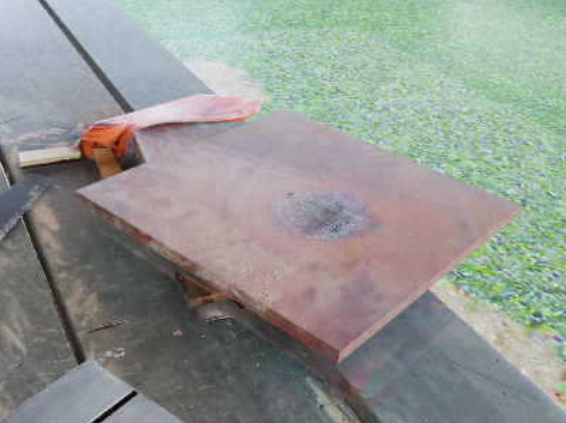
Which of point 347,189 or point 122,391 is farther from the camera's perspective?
point 347,189

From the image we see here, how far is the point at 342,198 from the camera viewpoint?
766mm

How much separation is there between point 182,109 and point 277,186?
0.256 metres

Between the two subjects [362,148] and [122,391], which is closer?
[122,391]

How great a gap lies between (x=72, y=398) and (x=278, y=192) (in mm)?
443

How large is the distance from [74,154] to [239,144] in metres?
0.232

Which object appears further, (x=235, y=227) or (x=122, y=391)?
(x=235, y=227)

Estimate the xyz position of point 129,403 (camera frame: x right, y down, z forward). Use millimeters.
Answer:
(-82, 102, 354)

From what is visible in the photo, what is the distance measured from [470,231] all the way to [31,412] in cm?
51.1

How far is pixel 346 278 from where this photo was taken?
635 mm

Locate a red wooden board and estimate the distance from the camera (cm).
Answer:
(338, 286), 62.3 cm

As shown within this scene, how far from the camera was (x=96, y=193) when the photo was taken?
730 mm

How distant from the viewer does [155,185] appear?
2.482 feet

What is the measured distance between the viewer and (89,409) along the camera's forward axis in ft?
1.141

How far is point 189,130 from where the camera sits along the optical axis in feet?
3.017

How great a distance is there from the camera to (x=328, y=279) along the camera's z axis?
2.070 feet

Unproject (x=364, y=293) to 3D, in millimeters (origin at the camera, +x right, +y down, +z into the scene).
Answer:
(74, 75, 617)

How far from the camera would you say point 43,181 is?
2.831 ft
